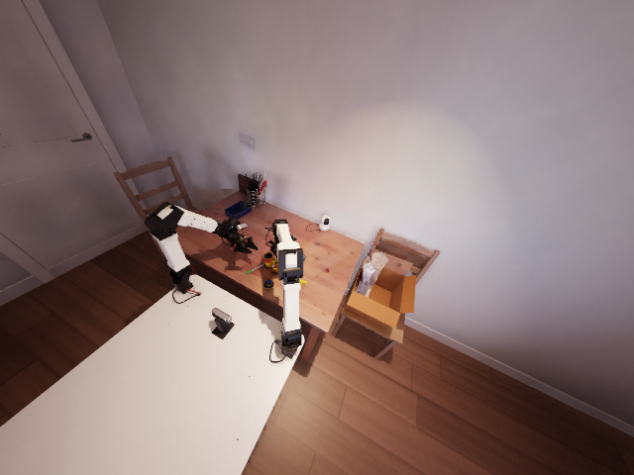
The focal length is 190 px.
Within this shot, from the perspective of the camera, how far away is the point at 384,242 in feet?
4.600

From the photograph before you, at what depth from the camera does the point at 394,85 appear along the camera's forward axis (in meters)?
0.897

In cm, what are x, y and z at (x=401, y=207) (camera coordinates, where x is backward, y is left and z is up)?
(-121.1, -53.5, 19.1)

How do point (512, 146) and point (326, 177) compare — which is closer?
point (512, 146)

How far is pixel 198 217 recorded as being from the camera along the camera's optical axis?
810 mm

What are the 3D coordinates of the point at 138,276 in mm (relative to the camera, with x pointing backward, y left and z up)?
(-1740, 1623, -355)

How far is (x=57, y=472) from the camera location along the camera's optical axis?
1.709 ft

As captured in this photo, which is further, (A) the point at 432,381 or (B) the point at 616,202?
(A) the point at 432,381

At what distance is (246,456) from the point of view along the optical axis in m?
0.595

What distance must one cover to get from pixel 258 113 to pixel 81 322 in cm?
198.3

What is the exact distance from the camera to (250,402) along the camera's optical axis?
0.687 meters

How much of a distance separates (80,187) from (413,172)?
8.125ft

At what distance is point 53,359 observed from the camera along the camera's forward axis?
124.4 cm

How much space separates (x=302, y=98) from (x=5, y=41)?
64.98 inches

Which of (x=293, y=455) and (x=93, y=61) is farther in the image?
(x=93, y=61)

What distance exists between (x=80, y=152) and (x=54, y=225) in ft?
1.962

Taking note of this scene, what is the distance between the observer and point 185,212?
74.3cm
